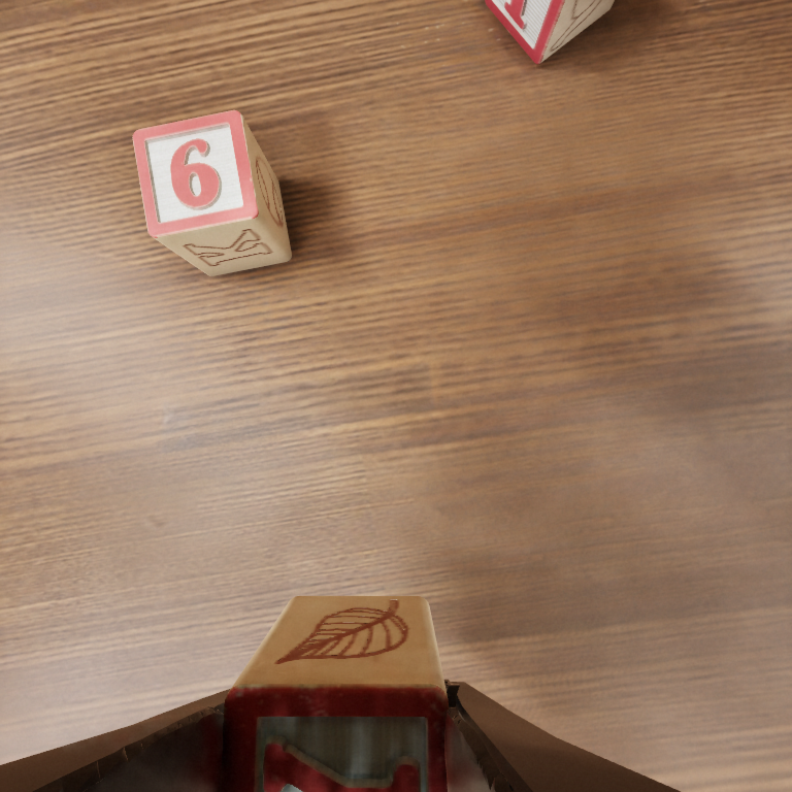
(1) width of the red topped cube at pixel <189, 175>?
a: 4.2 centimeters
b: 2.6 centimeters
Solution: a
